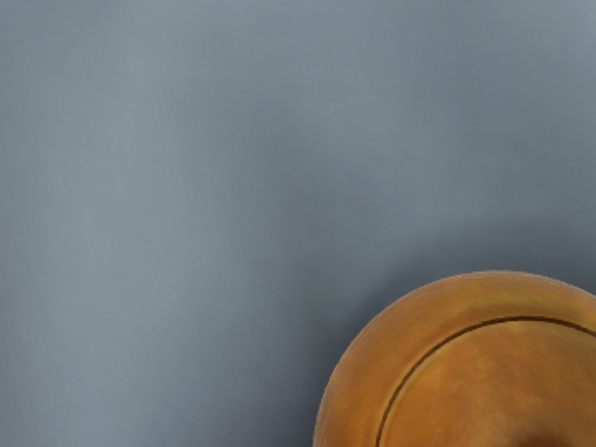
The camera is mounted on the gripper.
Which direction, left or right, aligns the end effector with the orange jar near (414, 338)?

right

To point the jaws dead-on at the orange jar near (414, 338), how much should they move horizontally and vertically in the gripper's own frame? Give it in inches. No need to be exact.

right: 1; down: 3

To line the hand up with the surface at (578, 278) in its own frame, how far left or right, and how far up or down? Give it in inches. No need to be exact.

right: 4; down: 3

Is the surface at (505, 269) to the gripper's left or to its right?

right

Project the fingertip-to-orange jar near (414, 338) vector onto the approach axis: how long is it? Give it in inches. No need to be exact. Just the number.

4

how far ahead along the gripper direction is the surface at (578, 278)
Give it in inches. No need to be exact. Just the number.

6

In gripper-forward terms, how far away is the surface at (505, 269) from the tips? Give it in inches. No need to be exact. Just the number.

6

